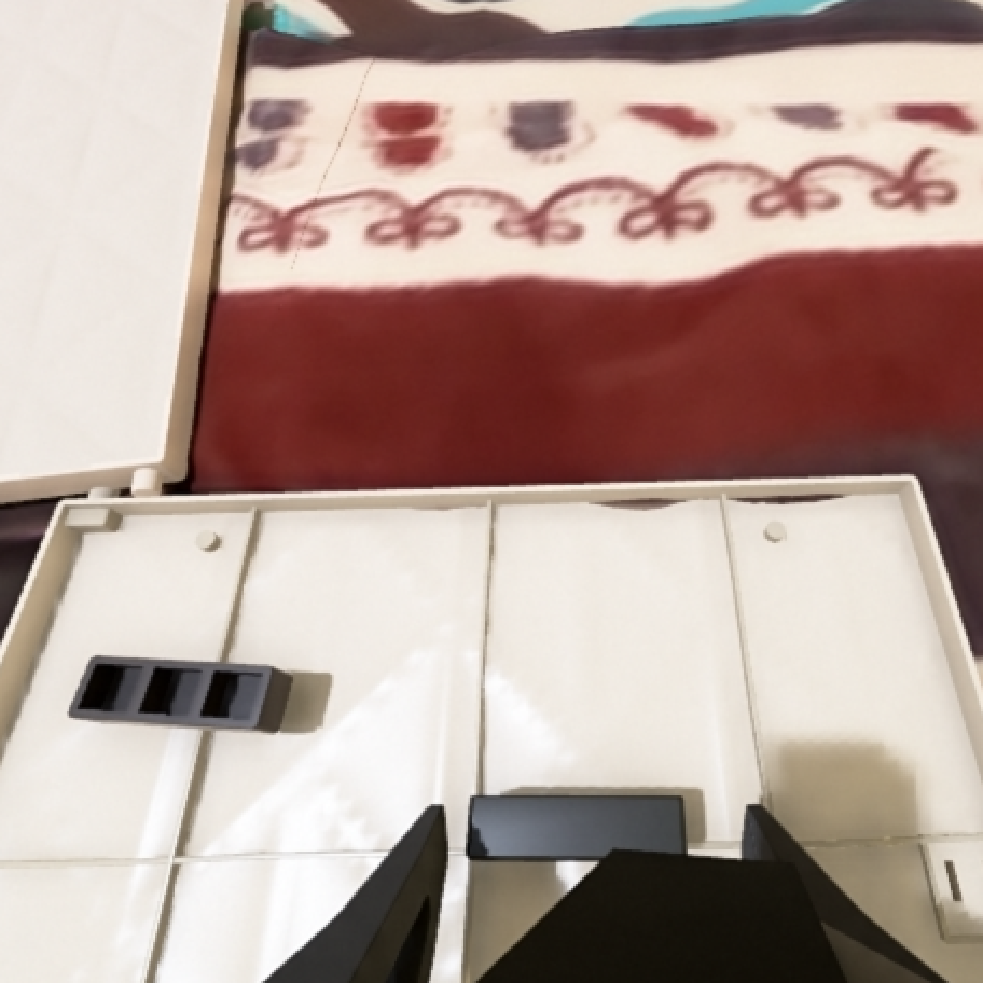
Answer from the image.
| fingertip plane to pixel x=74, y=578 | 61 millimeters. |
| fingertip plane to pixel x=537, y=867 | 10 millimeters. |
| fingertip plane to pixel x=919, y=333 | 113 millimeters. |
| hand lateral shift for pixel x=919, y=333 | Right 108 millimeters. |
| pixel x=74, y=578 left/right from fingers | Left 145 millimeters. |
| gripper aim correction toward pixel x=537, y=867 | Left 13 millimeters, down 23 millimeters. |
